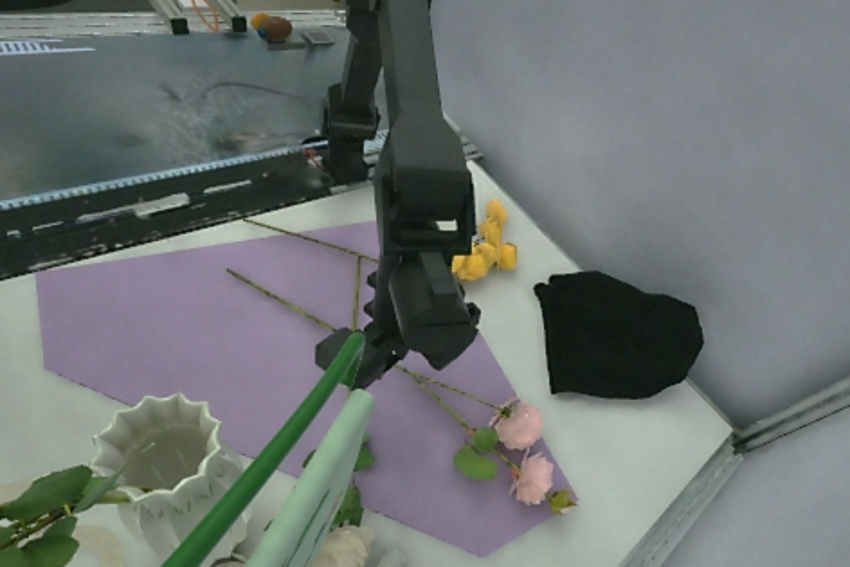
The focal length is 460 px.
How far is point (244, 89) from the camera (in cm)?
87.7
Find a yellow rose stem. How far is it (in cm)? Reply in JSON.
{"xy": [472, 265], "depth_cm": 72.4}
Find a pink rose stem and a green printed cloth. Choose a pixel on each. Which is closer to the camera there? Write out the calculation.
Pink rose stem: pixel (535, 474), depth ~ 55.4 cm
Green printed cloth: pixel (307, 517), depth ~ 20.2 cm
Compare the depths: 20.2 < 55.4
Closer: green printed cloth
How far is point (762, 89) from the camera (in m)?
0.565
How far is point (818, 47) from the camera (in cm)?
51.1
